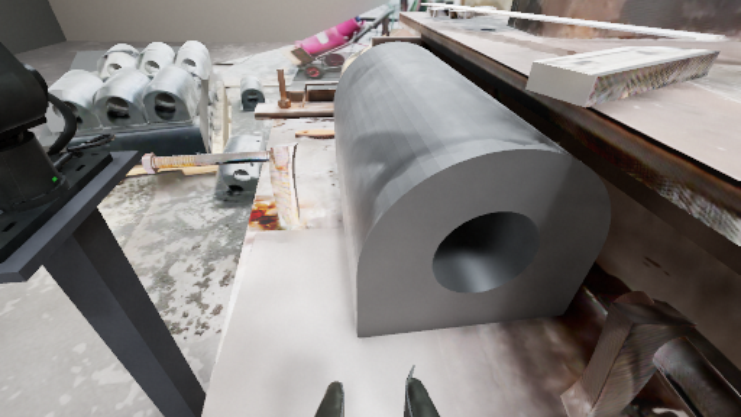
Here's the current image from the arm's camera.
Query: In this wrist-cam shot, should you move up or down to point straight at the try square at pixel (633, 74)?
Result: up
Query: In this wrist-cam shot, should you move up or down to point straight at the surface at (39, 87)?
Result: up
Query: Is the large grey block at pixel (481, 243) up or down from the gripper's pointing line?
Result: down
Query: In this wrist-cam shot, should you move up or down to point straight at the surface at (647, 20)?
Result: up
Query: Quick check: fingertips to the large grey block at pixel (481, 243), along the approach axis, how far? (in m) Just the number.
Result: 0.169
